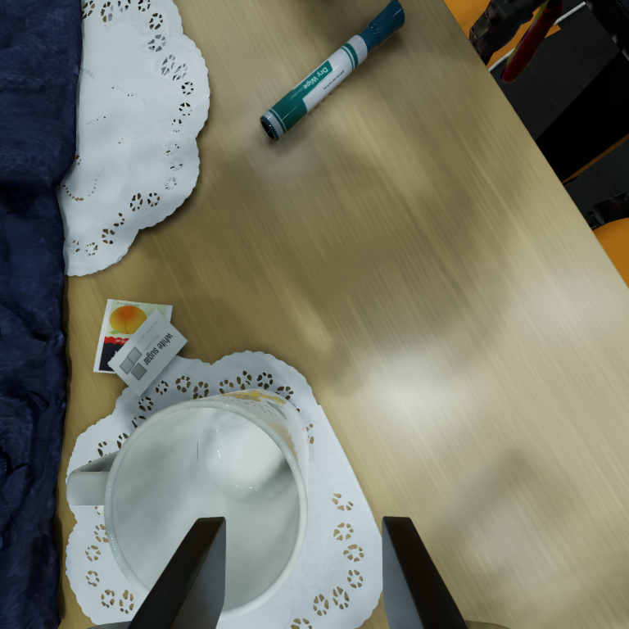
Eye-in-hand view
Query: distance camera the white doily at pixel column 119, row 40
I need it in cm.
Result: 25.4 cm
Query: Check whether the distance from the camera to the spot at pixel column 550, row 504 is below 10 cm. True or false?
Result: false
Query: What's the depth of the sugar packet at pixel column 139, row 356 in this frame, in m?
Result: 0.229 m
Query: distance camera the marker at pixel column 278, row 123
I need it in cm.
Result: 22.1 cm
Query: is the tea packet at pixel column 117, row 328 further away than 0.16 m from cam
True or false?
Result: true
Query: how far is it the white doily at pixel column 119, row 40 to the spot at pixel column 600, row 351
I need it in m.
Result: 0.448 m
